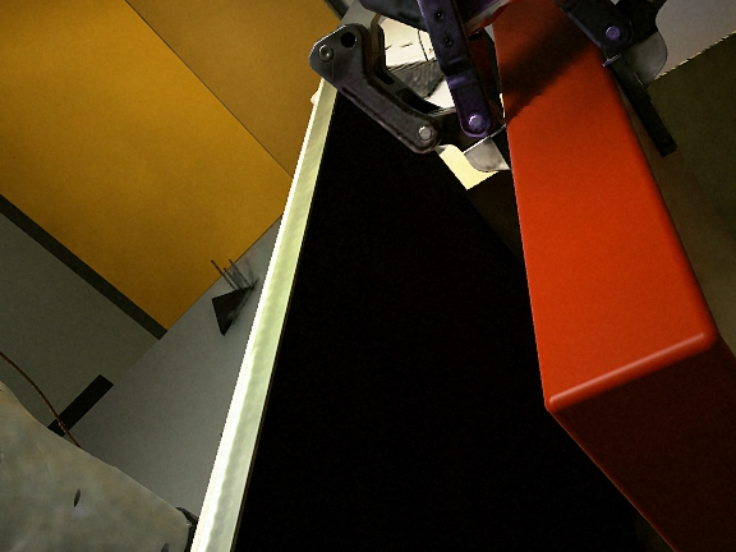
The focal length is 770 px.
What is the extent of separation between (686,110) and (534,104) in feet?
0.68

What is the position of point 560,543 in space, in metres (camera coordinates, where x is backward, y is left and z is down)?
(-0.354, -0.088, 0.122)

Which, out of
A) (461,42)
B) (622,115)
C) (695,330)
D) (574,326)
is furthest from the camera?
(461,42)

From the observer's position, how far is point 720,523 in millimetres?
192

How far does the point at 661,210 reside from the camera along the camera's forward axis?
0.629ft

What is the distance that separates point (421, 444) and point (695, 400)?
5.54 inches

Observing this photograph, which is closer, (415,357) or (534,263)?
(534,263)

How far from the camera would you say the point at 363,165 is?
0.37m

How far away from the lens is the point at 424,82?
2000mm

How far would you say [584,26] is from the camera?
10.04 inches

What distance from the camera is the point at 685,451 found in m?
0.18

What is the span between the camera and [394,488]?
263mm

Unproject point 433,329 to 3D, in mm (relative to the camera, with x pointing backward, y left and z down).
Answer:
(-351, -30, 24)

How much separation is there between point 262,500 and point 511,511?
0.510ft

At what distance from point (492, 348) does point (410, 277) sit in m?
0.07

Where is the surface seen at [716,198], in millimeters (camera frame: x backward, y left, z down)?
(-473, -212, -47)

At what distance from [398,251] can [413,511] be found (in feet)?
0.43

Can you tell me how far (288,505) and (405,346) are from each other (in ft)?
0.38

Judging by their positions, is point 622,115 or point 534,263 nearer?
point 534,263

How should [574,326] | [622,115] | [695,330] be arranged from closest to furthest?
[695,330]
[574,326]
[622,115]

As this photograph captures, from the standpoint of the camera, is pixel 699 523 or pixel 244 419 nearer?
pixel 699 523

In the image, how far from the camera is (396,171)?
406 mm

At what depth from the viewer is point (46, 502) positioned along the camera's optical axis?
1.774 ft
